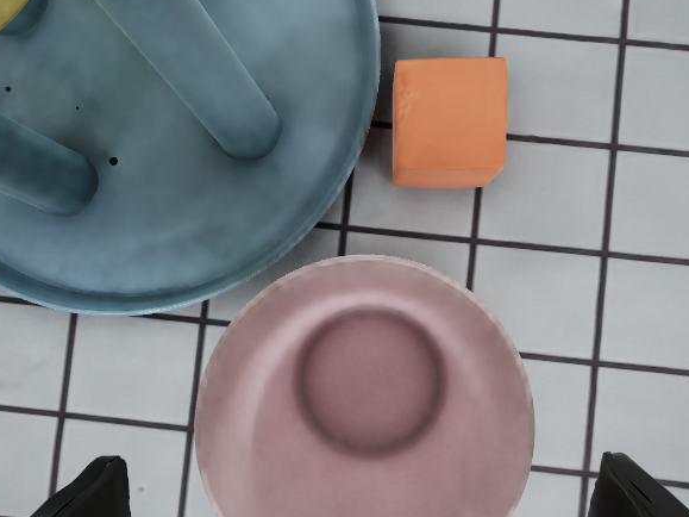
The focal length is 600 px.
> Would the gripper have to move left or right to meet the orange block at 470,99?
It's right for the orange block at 470,99.
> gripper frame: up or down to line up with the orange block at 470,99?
In the gripper's own frame, pointing straight at the orange block at 470,99 requires the gripper to move up.
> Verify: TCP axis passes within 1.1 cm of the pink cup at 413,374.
no
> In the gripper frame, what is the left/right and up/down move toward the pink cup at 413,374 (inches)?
You'd move 0.6 in to the right and 0.8 in down.
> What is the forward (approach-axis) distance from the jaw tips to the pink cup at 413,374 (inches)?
3.1 in.
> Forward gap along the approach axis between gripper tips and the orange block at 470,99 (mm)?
Looks like 86 mm.
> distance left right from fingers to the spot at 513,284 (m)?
Close to 0.052 m to the right.
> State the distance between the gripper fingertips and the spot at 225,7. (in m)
My estimate: 0.177 m.
